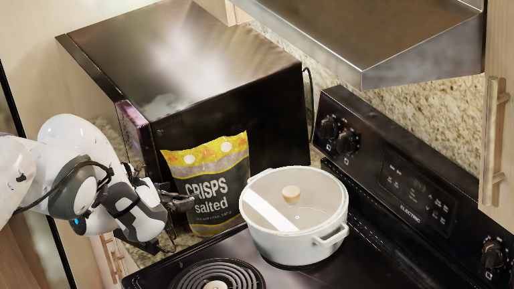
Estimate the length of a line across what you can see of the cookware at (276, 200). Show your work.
Real size ≈ 24.7 cm
Edges: (239, 200), (345, 200)
Apparent size = 345 - 239 = 106 px
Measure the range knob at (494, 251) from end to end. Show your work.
Real size ≈ 5.3 cm
Edges: (491, 268), (496, 240)
Apparent size = √((496 - 491)² + (268 - 240)²) = 28 px
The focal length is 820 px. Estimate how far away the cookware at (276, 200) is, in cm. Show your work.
Distance from the camera = focal length · real size / apparent size = 820 · 24.7 / 106 = 191.1 cm
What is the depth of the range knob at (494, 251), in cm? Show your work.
Distance from the camera = focal length · real size / apparent size = 820 · 5.3 / 28 = 155.2 cm
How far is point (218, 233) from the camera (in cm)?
202.1
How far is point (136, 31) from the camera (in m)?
2.356
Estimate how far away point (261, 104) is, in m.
2.101
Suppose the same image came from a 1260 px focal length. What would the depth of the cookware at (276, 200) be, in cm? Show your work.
Distance from the camera = focal length · real size / apparent size = 1260 · 24.7 / 106 = 293.6 cm
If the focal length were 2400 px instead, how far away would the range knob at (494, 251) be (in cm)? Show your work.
Distance from the camera = focal length · real size / apparent size = 2400 · 5.3 / 28 = 454.3 cm
